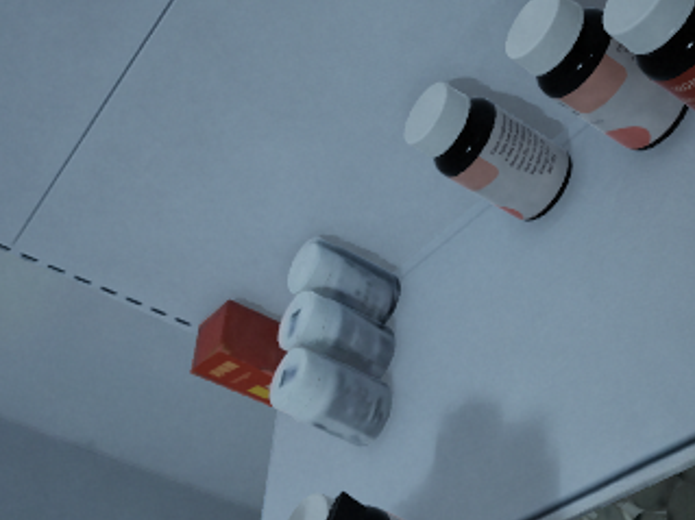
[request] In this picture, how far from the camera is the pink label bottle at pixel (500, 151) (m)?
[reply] 0.678 metres
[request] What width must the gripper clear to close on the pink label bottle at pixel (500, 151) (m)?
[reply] 0.059 metres
